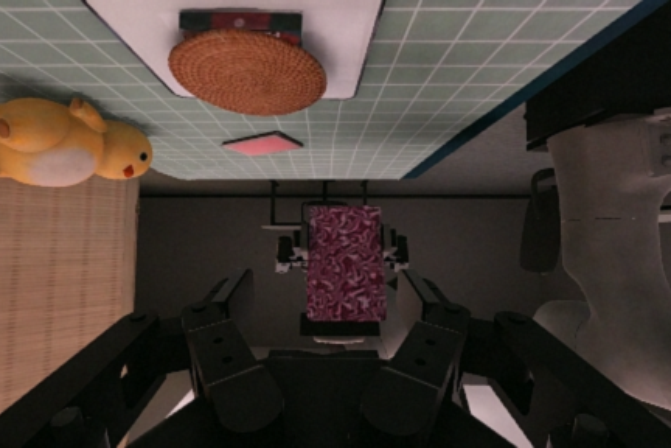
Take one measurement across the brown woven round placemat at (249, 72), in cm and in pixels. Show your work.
Physical size ≈ 14.2 cm
Edge pixels: (169, 56), (326, 88)
Size in pixels = √((326 − 169)² + (88 − 56)²) = 160 px
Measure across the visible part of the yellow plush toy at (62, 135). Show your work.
Physical size ≈ 10.4 cm
Edge pixels: (62, 104), (62, 186)
Size in pixels = 186 − 104 = 82 px
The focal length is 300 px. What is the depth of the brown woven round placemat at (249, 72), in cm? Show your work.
Depth = focal length × physical size / size in pixels = 300 × 14.2 / 160 = 26.6 cm
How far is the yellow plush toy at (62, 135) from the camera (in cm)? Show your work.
Depth = focal length × physical size / size in pixels = 300 × 10.4 / 82 = 38.0 cm
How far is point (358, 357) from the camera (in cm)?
8.3
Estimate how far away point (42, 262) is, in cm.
78.0
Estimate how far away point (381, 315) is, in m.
0.210
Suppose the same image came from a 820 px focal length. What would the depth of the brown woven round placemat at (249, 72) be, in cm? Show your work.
Depth = focal length × physical size / size in pixels = 820 × 14.2 / 160 = 72.8 cm
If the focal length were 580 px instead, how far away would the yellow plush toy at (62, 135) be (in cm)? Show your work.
Depth = focal length × physical size / size in pixels = 580 × 10.4 / 82 = 73.6 cm
